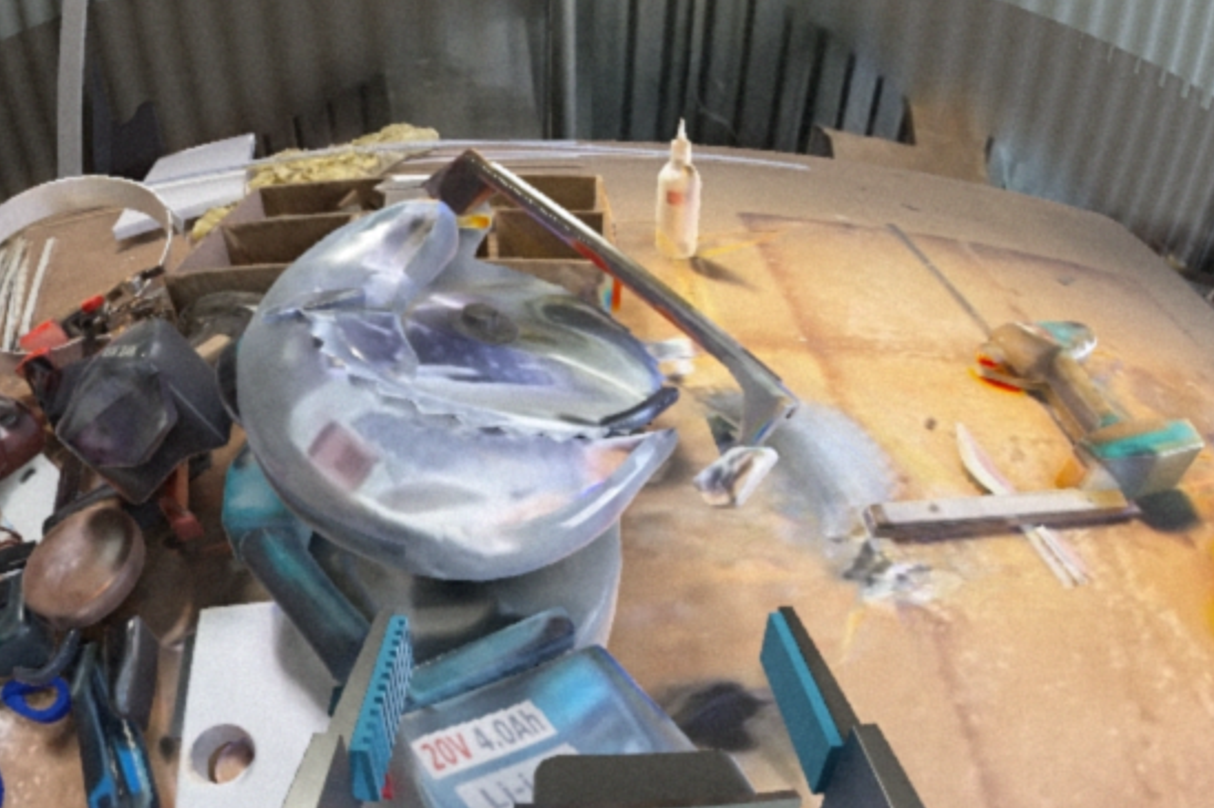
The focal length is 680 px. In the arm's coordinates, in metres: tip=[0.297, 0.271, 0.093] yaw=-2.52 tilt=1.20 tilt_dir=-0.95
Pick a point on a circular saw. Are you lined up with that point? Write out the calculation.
Circular saw: at (417, 446)
Spot straight below the gripper: (577, 759)
Offset right in the image ~ -0.057 m
Offset up in the image ~ 0.092 m
Image right, in the arm's axes = (cos(yaw), sin(yaw)) = (cos(-2.52), sin(-2.52)) = (-0.813, -0.582)
Image up, in the arm's axes = (-sin(yaw), cos(yaw)) = (0.582, -0.813)
Move = offset right * image right + offset up * image up = -0.057 * (-0.813, -0.582) + 0.092 * (0.582, -0.813) = (0.100, -0.042) m
New position = tip + move = (0.297, 0.271) + (0.100, -0.042) = (0.397, 0.229) m
Length of the move = sqrt(0.100**2 + (-0.042)**2) = 0.108 m
Lined up (within 0.02 m)? 0.108 >= 0.02, so no
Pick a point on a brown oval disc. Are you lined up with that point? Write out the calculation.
Brown oval disc: at (87, 556)
Spot straight below the gripper: (577, 759)
Offset right in the image ~ -0.273 m
Offset up in the image ~ 0.110 m
Image right, in the arm's axes = (cos(yaw), sin(yaw)) = (cos(-2.52), sin(-2.52)) = (-0.813, -0.582)
Image up, in the arm's axes = (-sin(yaw), cos(yaw)) = (0.582, -0.813)
Move = offset right * image right + offset up * image up = -0.273 * (-0.813, -0.582) + 0.110 * (0.582, -0.813) = (0.286, 0.069) m
New position = tip + move = (0.297, 0.271) + (0.286, 0.069) = (0.583, 0.340) m
Length of the move = sqrt(0.286**2 + 0.069**2) = 0.294 m
Lined up (within 0.02 m)? 0.294 >= 0.02, so no
